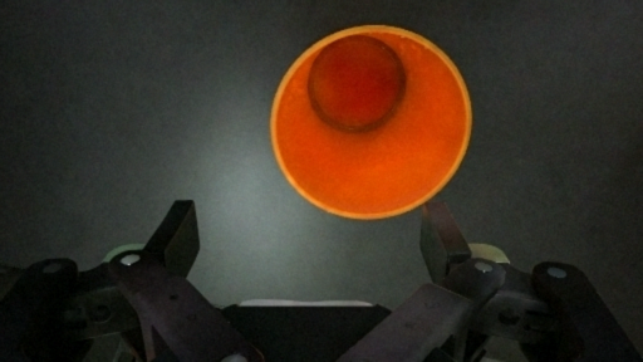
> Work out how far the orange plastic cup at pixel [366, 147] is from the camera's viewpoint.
Roughly 0.254 metres
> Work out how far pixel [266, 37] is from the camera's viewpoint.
Roughly 0.256 metres
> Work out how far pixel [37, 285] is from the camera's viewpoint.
Roughly 0.124 metres
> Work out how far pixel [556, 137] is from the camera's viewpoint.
Roughly 0.279 metres
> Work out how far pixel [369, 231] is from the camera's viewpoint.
Roughly 0.303 metres
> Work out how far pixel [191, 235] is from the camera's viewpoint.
Roughly 0.174 metres
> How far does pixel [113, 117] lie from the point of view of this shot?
Roughly 0.273 metres
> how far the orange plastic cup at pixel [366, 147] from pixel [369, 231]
Roughly 0.069 metres
